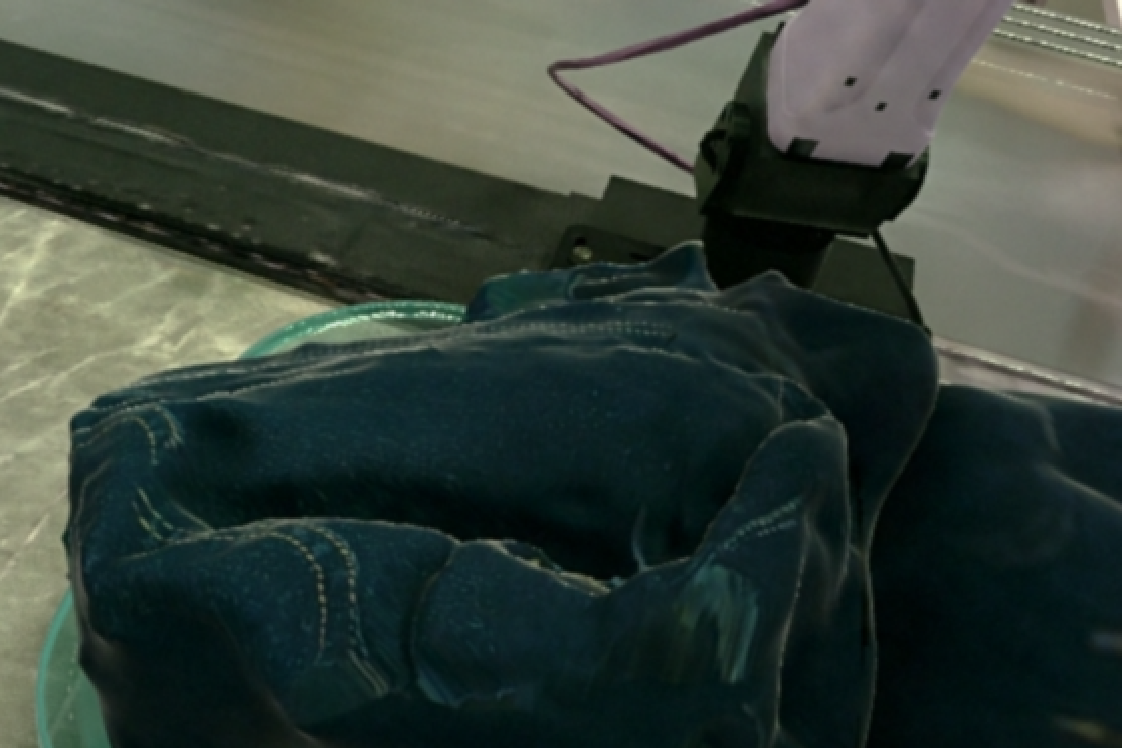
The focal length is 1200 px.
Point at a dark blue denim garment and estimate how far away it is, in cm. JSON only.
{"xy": [632, 570], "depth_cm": 31.4}
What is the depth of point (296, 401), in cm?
32.9
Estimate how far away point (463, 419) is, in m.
0.318
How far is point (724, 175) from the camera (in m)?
0.525
